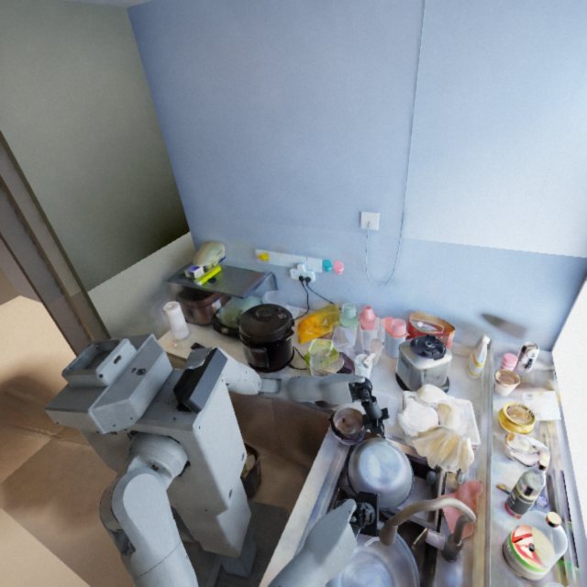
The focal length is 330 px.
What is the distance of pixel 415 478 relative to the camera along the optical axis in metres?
1.338

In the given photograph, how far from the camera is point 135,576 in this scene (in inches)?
27.62

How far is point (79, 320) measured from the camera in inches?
68.46

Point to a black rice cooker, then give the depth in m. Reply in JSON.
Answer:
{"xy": [283, 354], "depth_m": 1.700}

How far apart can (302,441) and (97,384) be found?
4.434 feet

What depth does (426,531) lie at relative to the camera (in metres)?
1.042

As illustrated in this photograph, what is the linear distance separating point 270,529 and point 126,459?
3.819 ft

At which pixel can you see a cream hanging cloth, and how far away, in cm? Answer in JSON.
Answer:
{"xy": [448, 454], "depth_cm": 115.6}

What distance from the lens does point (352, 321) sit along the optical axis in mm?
1806

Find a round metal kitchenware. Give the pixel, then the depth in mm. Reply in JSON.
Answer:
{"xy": [385, 467], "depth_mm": 1150}

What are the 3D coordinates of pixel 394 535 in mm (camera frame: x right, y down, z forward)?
(276, 659, 893)

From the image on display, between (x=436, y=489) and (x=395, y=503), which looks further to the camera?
(x=436, y=489)

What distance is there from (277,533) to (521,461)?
117.6 cm

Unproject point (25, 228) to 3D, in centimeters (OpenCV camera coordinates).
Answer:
(-118.6, -28.6, 144.8)

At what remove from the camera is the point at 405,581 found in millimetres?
1133

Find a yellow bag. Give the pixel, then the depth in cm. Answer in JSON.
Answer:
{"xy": [329, 315], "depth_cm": 189.6}

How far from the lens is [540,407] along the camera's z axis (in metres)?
1.268

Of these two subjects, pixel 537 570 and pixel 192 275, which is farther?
pixel 192 275

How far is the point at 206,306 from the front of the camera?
6.713ft

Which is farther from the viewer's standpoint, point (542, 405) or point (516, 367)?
point (516, 367)

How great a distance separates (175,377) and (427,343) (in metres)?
1.119
